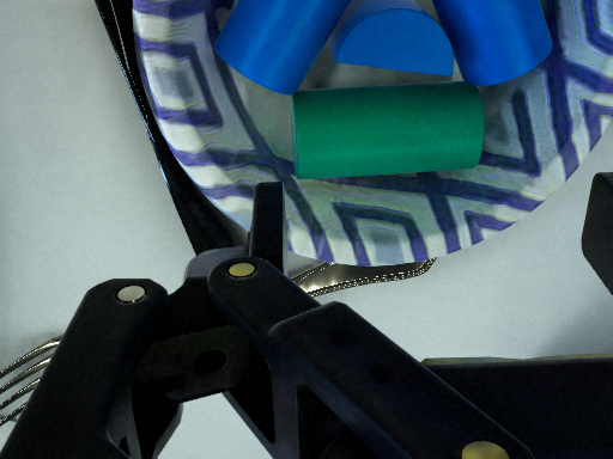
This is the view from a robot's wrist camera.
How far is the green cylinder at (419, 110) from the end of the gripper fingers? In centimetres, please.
5.5 centimetres
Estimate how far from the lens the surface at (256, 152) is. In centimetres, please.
23.2 centimetres
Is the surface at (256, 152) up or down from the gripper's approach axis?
down
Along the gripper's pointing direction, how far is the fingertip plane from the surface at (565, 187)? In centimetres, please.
8.8 centimetres
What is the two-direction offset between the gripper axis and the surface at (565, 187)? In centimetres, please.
right 7.1 centimetres and down 3.8 centimetres
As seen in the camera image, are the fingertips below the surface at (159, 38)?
yes
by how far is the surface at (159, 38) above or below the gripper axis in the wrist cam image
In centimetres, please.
up 3.0 centimetres
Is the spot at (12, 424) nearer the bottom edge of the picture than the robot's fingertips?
yes
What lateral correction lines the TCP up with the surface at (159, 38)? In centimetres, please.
left 7.0 centimetres
